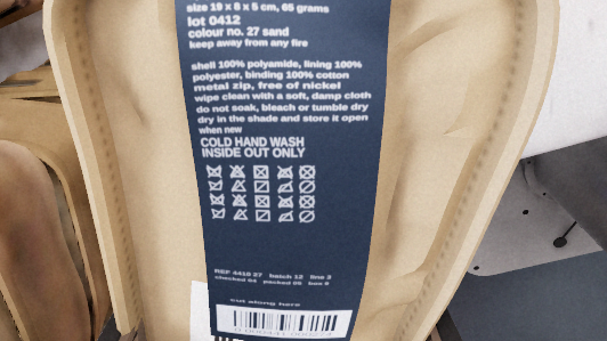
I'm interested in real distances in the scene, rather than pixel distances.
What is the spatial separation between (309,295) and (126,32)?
0.064m

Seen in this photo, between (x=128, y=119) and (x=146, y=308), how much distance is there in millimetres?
51

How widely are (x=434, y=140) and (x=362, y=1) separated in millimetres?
29

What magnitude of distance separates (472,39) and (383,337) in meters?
0.076

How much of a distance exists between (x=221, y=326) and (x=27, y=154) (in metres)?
0.127

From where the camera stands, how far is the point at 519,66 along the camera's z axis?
7.1cm

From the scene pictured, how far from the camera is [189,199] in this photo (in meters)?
0.087

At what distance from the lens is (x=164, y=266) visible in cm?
9.7

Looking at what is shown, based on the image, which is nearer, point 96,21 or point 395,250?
point 96,21

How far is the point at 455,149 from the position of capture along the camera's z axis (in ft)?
0.260

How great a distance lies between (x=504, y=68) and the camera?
0.074 meters

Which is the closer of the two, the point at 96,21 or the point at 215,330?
the point at 96,21

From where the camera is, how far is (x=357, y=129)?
0.251 ft

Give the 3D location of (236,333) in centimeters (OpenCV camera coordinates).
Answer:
(-1.6, 3.9, 10.0)

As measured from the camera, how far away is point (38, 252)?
172 mm

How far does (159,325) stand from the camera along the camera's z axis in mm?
107

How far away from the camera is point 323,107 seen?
0.246 ft

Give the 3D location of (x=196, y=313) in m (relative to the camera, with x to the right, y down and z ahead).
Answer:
(-0.026, 0.035, 0.101)

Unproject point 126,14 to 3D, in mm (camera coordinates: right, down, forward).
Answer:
(-30, -26, 71)

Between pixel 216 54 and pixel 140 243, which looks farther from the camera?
pixel 140 243
